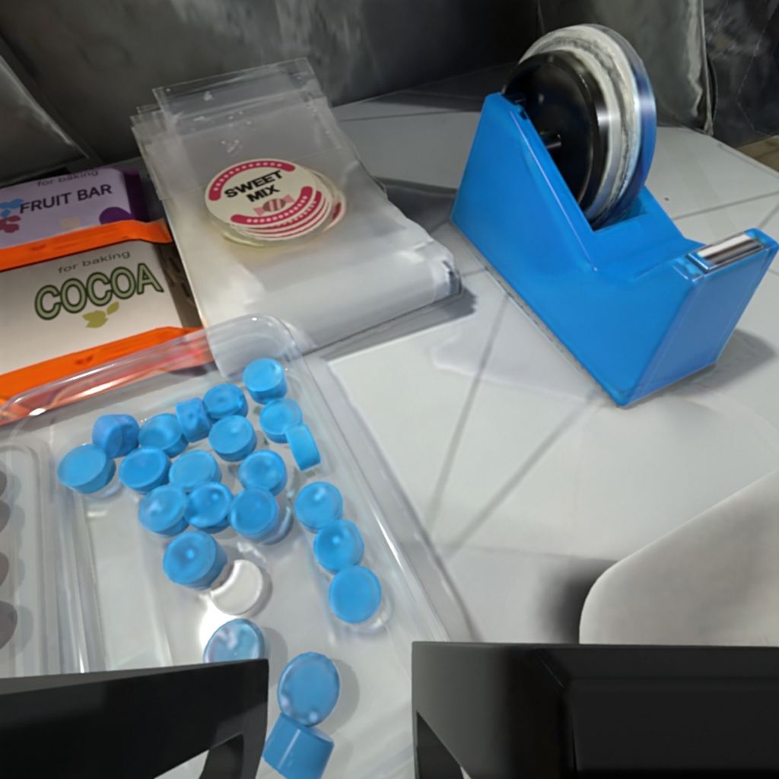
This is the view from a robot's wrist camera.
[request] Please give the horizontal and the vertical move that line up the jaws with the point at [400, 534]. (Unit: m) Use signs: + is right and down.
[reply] 0.014, -0.012
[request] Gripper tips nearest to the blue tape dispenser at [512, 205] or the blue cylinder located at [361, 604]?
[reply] blue cylinder
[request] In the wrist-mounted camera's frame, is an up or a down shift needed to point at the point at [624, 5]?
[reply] up
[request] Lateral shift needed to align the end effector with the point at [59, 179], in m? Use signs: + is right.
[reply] -0.204
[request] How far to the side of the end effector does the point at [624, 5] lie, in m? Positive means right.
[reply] 0.176
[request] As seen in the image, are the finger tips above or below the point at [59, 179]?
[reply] below
